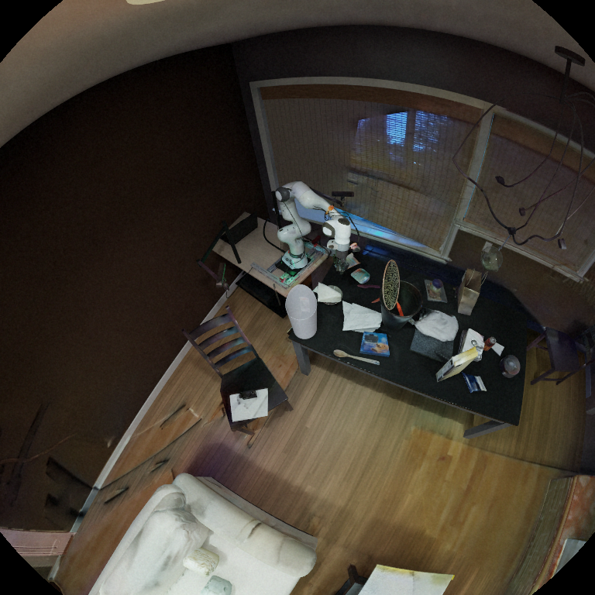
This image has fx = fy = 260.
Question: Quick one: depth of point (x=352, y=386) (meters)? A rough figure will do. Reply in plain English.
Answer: Point (x=352, y=386) sits 2.2 metres from the camera.

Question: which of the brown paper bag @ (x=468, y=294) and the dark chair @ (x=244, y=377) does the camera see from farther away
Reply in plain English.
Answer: Comparing the dark chair @ (x=244, y=377) and the brown paper bag @ (x=468, y=294), the more distant object is the dark chair.

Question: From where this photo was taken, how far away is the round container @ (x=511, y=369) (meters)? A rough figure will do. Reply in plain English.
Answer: The round container @ (x=511, y=369) lies at roughly 1.3 metres from the camera.

